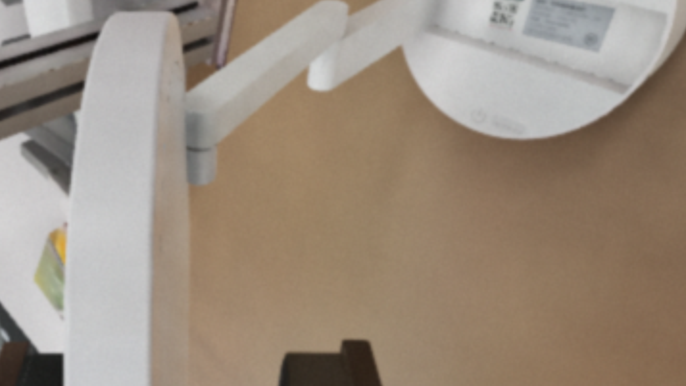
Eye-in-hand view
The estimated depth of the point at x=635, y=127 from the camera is 0.314 metres.
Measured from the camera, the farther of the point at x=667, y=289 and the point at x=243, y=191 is the point at x=243, y=191.
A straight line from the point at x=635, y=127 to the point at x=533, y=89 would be 0.058 metres long.
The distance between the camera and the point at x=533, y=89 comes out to 0.293 metres.
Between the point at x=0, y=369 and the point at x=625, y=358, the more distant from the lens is the point at x=625, y=358.
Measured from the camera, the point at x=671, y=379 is 0.358 metres away.
